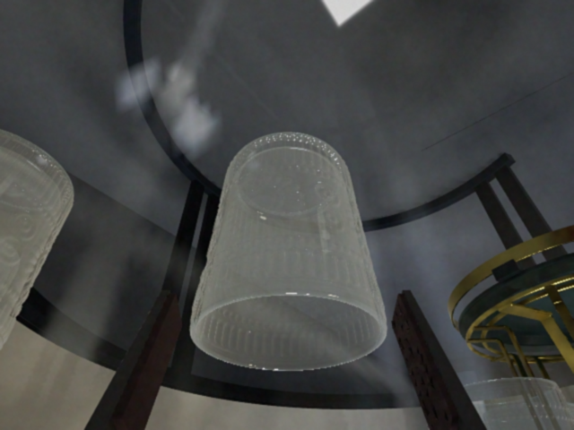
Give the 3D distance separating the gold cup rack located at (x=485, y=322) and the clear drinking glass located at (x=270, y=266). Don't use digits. Twenty-nine centimetres.
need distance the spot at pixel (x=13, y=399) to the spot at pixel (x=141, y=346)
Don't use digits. Sixty-one centimetres.
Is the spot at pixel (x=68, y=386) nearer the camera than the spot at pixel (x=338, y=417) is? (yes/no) Yes.
